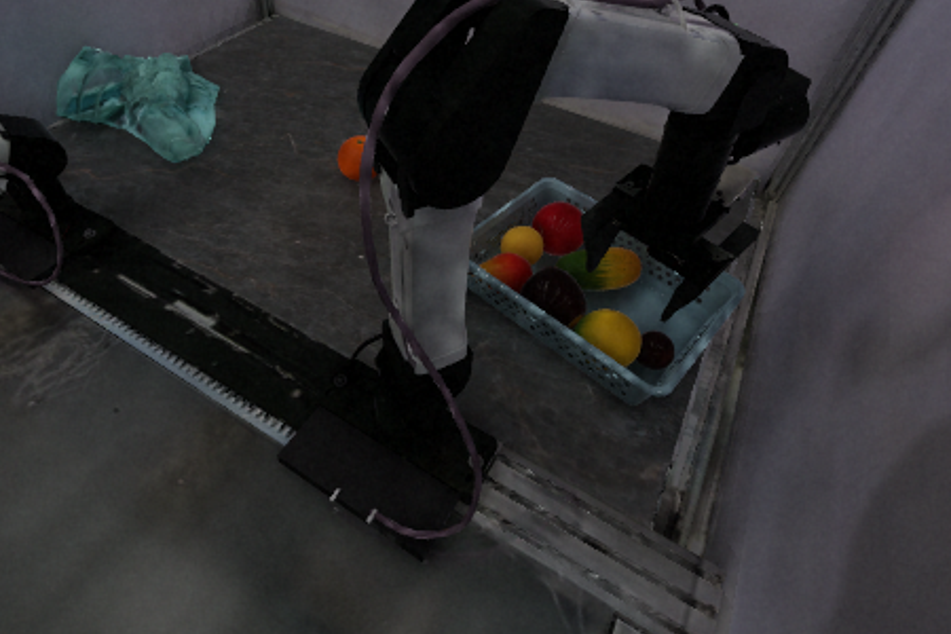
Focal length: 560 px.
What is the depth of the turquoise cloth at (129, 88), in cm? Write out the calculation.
Real size ~ 28.9 cm
Edges: (70, 64), (215, 123)
Size in pixels = sqrt((215 - 70)**2 + (123 - 64)**2) = 157 px
Depth = focal length * real size / size in pixels = 560 * 28.9 / 157 = 103.1 cm
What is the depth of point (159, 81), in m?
1.022
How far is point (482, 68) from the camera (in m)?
0.289
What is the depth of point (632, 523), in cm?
57.3
